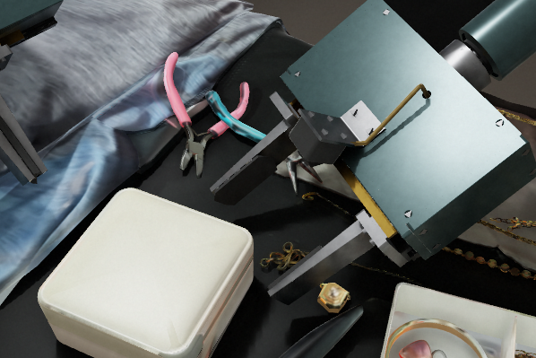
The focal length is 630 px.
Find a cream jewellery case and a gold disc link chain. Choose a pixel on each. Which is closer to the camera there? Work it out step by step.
Cream jewellery case: pixel (143, 274), depth ≈ 36.6 cm
Gold disc link chain: pixel (480, 259), depth ≈ 43.8 cm
Comparison: 36.6 < 43.8
Closer to the camera: cream jewellery case
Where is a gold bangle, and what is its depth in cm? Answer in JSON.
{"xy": [448, 327], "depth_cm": 39.6}
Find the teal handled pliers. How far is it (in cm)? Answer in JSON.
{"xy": [214, 105], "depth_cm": 50.5}
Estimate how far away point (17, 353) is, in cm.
38.4
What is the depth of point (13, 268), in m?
0.41
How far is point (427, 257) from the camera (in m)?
0.37
